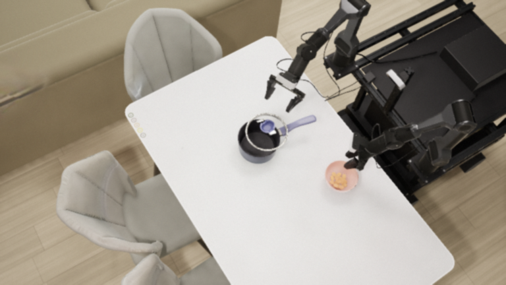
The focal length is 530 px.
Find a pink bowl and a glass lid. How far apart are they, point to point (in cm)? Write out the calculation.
Pink bowl: at (337, 167), depth: about 210.1 cm
Glass lid: at (269, 127), depth: about 204.1 cm
Difference in the image plane: about 31.5 cm
Depth difference = 210.1 - 204.1 = 6.0 cm
Distance = sqrt(difference in the image plane^2 + depth difference^2) = sqrt(31.5^2 + 6.0^2) = 32.1 cm
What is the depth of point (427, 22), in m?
3.466
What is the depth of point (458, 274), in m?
2.727
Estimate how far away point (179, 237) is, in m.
2.249
